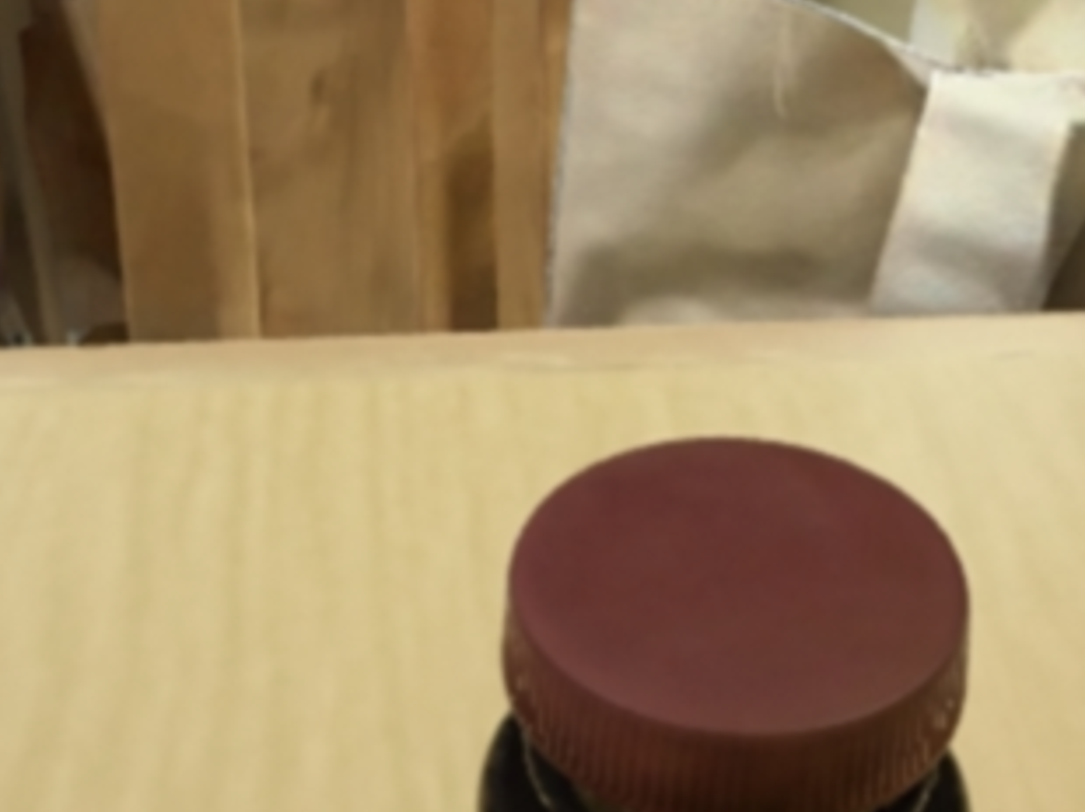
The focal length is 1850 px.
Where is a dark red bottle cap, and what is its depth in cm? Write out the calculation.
Pixel: (740, 712)
Endpoints: (504, 637), (968, 637)
Size in the image = 968 - 504 = 464 px
Real size ≈ 3.9 cm
Distance = focal length * real size / size in the image = 1850 * 3.9 / 464 = 15.5 cm
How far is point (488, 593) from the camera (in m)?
0.299
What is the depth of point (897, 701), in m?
0.149
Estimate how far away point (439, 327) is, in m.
0.668
